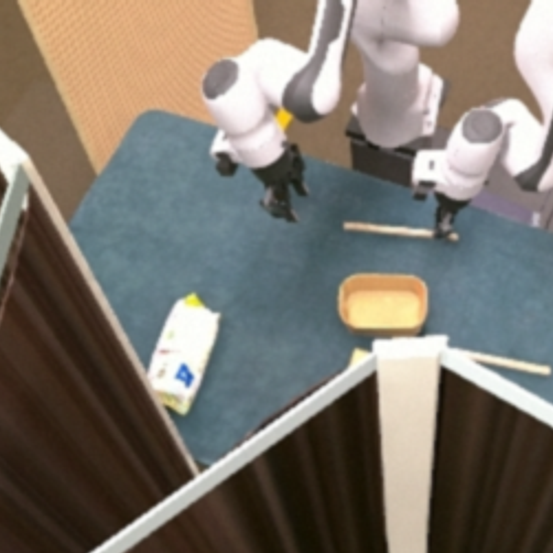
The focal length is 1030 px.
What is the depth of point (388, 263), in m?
2.07
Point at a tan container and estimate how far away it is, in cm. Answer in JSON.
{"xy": [386, 305], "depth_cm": 201.6}
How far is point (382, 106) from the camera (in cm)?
209.1
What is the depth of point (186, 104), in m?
2.76
